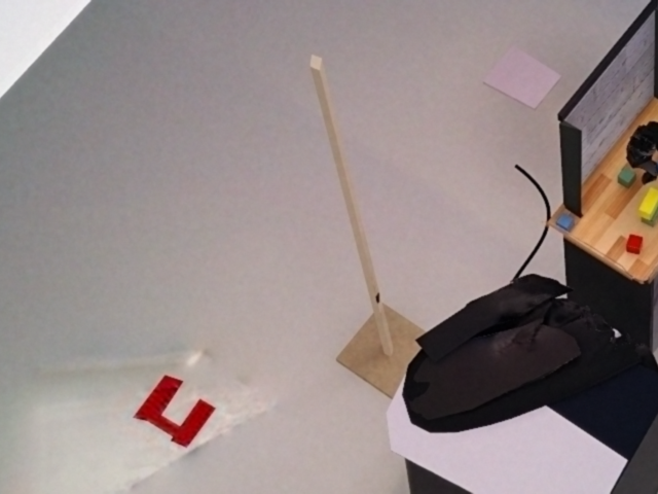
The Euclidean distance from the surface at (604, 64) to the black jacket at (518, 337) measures 0.60 m.
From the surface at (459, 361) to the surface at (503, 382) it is 0.11 m.
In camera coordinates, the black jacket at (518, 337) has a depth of 4.44 m.
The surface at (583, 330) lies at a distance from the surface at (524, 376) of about 0.16 m.
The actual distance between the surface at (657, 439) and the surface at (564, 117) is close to 0.75 m.
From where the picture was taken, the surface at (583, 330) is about 4.43 m away.
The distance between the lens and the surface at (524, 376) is 4.40 m.
